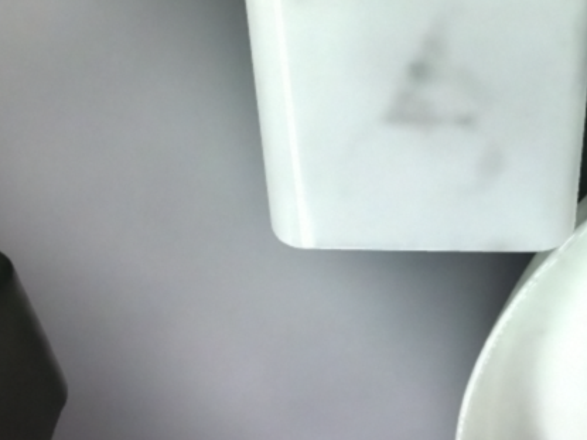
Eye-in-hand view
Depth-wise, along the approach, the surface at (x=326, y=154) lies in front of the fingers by 0.042 meters.
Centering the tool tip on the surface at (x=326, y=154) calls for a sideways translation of 0.008 meters left.
